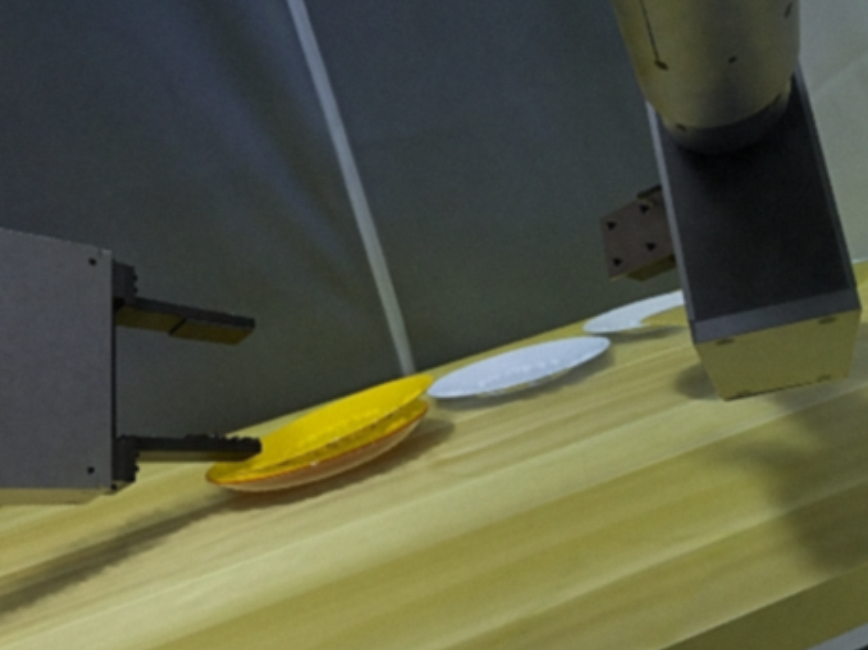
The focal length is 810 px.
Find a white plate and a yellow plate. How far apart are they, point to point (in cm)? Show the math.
White plate: pixel (464, 381), depth: about 64.6 cm
Yellow plate: pixel (336, 428), depth: about 54.6 cm
Difference across the image: about 8.8 cm
Depth difference = 64.6 - 54.6 = 10.0 cm
Total distance = sqrt(difference across the image^2 + depth difference^2) = sqrt(8.8^2 + 10.0^2) = 13.3 cm
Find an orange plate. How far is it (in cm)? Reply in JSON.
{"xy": [385, 443], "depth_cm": 48.4}
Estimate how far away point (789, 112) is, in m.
0.227
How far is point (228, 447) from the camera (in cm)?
49.5
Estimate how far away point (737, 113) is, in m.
0.206
